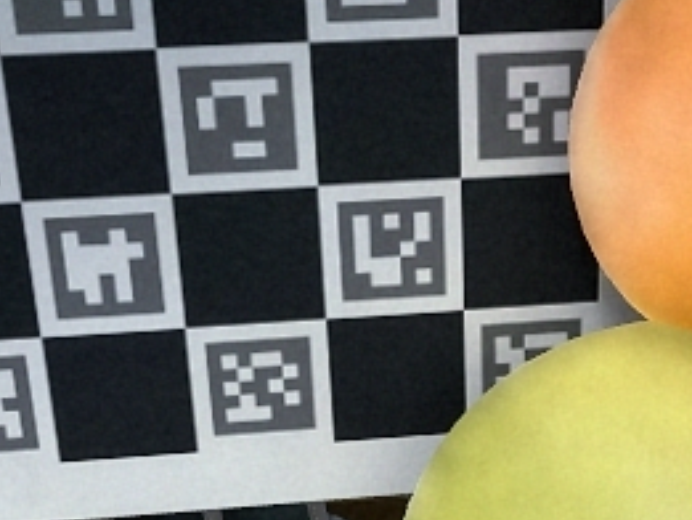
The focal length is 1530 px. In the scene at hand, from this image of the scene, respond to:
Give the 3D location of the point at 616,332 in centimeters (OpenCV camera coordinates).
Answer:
(3.7, 1.0, 20.8)

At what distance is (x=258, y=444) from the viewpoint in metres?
0.232

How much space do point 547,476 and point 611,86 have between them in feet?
0.168

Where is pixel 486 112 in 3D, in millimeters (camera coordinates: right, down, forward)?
(20, -21, 216)

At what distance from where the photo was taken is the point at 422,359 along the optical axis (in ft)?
0.750

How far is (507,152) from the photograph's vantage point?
0.716ft

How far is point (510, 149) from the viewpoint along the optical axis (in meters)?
0.218

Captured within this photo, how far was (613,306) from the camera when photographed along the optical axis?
22.8 cm

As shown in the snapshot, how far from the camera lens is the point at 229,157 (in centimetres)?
21.6

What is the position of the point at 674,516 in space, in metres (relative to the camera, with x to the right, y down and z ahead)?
(0.040, 0.031, 0.181)

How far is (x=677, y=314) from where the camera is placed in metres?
0.203

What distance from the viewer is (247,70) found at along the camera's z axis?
0.212m

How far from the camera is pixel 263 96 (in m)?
0.213
